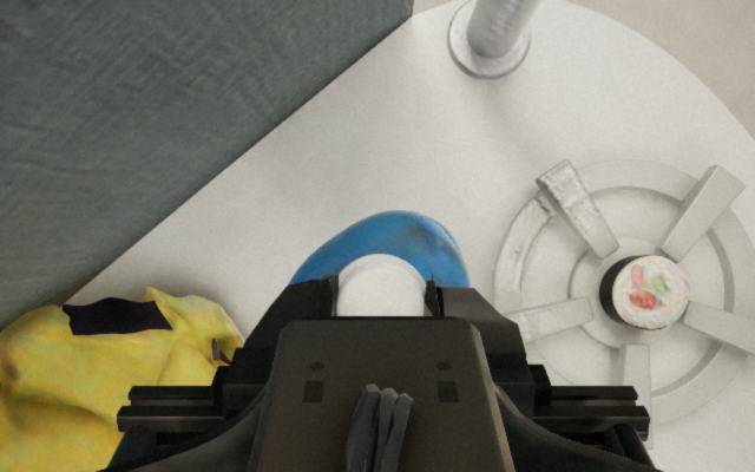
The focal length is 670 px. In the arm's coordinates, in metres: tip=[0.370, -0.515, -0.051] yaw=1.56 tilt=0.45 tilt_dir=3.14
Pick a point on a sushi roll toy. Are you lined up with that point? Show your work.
Sushi roll toy: pixel (657, 281)
Where the gripper would land: (379, 308)
Gap right in the image ≈ 0.122 m
Gap up in the image ≈ 0.002 m
Image right, in the arm's axes = (cos(yaw), sin(yaw)) = (cos(1.56), sin(1.56)) = (0.011, 1.000)
Image up, in the arm's axes = (-sin(yaw), cos(yaw)) = (-1.000, 0.011)
Move = gap right × image right + gap up × image up = 0.122 × (0.011, 1.000) + 0.002 × (-1.000, 0.011) = (-0.001, 0.122) m
Goal = tip + move = (0.370, -0.515) + (-0.001, 0.122) = (0.369, -0.393) m
Distance to move = √((-0.001)² + 0.122²) = 0.122 m
Lined up (within 0.02 m)? 0.122 ≥ 0.02, so no
